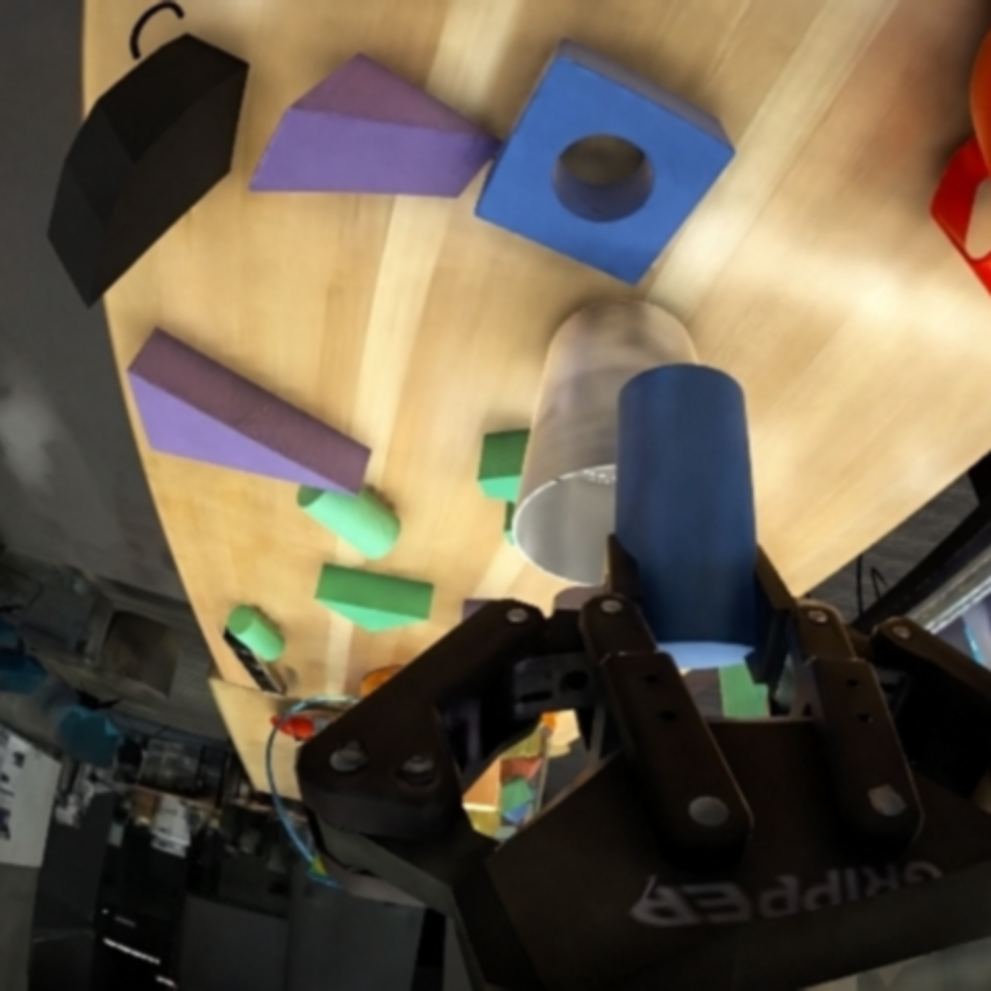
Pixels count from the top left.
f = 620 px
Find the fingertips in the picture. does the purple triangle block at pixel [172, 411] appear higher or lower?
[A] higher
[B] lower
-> A
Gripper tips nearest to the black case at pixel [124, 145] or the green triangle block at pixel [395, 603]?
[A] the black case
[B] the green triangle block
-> A
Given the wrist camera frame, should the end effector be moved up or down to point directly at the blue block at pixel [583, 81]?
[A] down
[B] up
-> B
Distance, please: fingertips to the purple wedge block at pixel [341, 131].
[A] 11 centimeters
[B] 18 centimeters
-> B
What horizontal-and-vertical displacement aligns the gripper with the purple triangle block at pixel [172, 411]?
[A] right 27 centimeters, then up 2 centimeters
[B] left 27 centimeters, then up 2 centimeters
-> B
